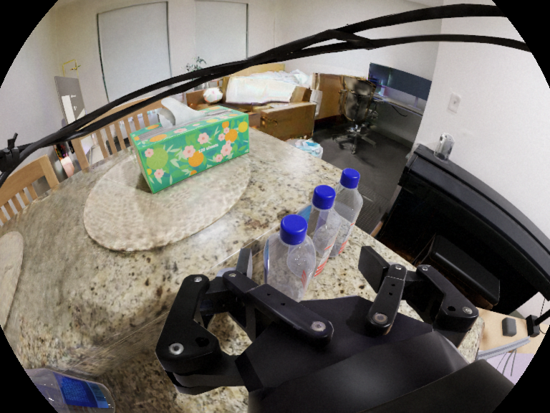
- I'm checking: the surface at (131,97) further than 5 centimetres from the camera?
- Yes
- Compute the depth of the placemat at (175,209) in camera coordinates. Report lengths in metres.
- 0.306 metres
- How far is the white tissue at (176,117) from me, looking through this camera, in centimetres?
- 33.7 centimetres
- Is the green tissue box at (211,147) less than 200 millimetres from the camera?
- No
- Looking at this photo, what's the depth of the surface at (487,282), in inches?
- 25.8 inches
